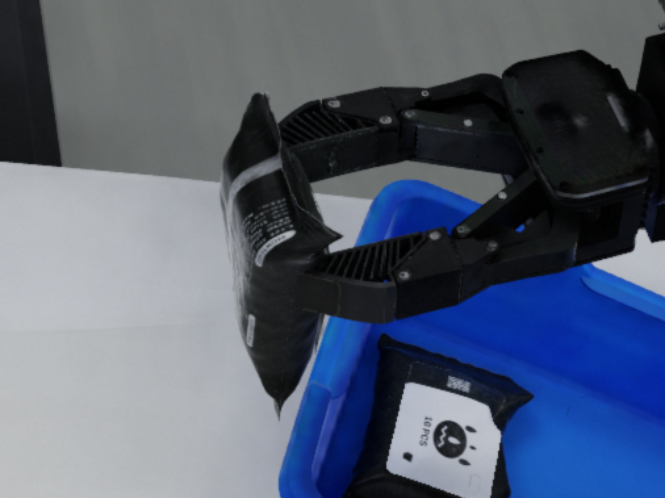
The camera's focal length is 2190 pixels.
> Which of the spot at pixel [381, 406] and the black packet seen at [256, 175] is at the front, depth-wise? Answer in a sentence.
Of the spot at pixel [381, 406] and the black packet seen at [256, 175], nearest the camera position is the black packet seen at [256, 175].
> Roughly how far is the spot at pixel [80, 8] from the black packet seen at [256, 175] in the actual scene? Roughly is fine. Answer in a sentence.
The straight-line distance between the spot at pixel [80, 8] and the black packet seen at [256, 175] is 5 ft.
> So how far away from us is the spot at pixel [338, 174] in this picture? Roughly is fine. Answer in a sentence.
Measured from the camera, the spot at pixel [338, 174] is 3 ft away.
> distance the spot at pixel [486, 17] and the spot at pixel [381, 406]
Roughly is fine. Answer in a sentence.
The Euclidean distance from the spot at pixel [486, 17] to the spot at pixel [381, 406] measures 5 ft.
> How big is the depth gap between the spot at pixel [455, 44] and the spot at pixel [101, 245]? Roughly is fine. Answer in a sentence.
Relative to the camera, the spot at pixel [455, 44] is deeper than the spot at pixel [101, 245] by 5 ft.
